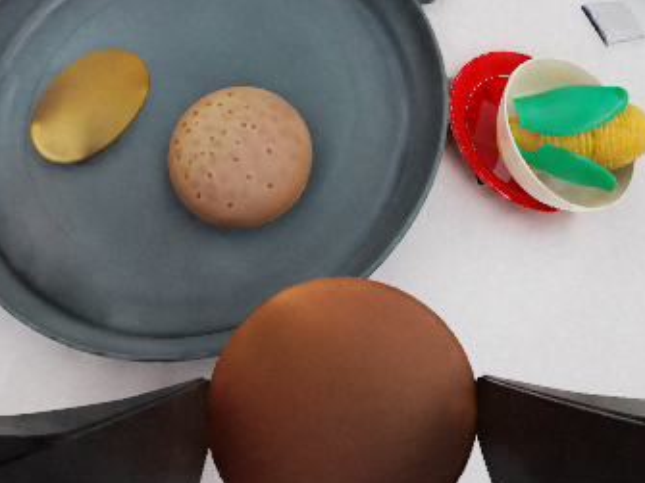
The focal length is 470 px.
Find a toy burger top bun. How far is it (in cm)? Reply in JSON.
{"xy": [247, 183], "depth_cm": 18.9}
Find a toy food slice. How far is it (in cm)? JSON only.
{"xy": [58, 120], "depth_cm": 20.6}
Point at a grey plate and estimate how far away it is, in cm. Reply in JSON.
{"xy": [114, 268], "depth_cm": 19.2}
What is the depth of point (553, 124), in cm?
18.8
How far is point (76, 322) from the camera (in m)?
0.169
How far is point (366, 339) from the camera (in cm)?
10.8
